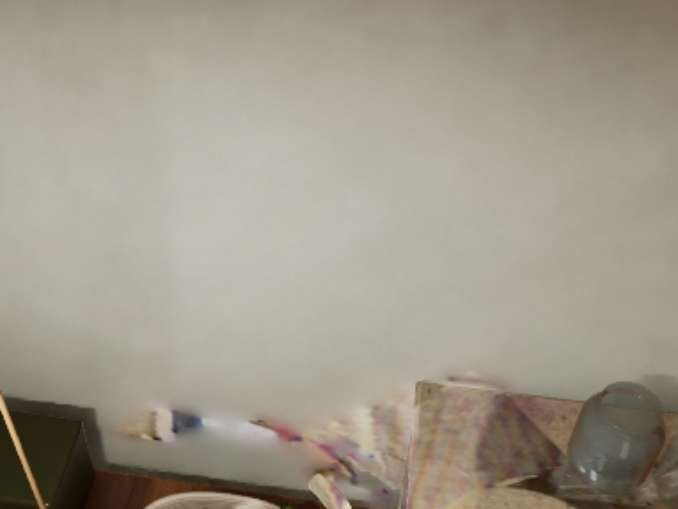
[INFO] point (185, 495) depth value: 1.3 m.
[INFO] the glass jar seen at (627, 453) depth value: 1.2 m.
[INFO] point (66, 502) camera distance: 1.3 m.
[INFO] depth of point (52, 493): 1.3 m.
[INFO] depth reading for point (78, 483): 1.3 m.
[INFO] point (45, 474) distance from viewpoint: 1.3 m.
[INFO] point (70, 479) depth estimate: 1.3 m.
